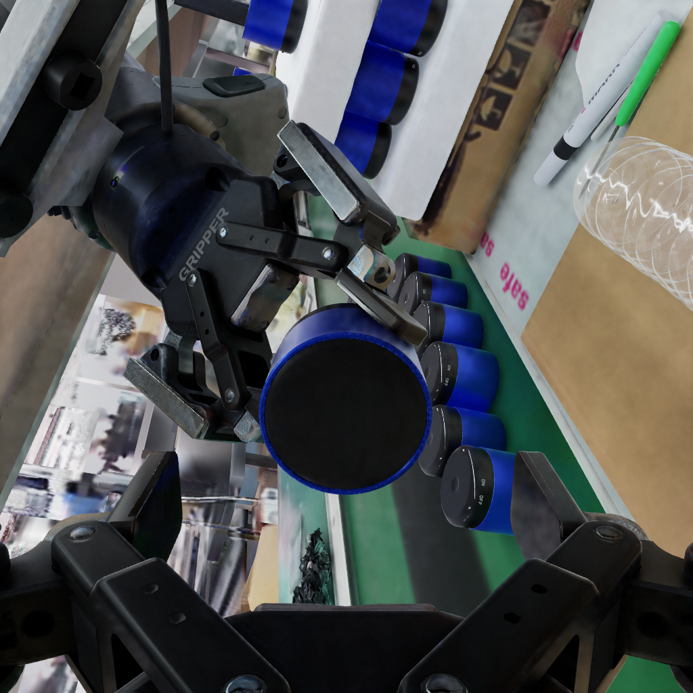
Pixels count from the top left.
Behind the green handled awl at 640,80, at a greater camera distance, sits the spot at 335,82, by 5 in.
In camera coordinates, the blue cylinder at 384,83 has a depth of 22 in.
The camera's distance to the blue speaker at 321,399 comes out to 9 in.
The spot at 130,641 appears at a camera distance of 4 in.
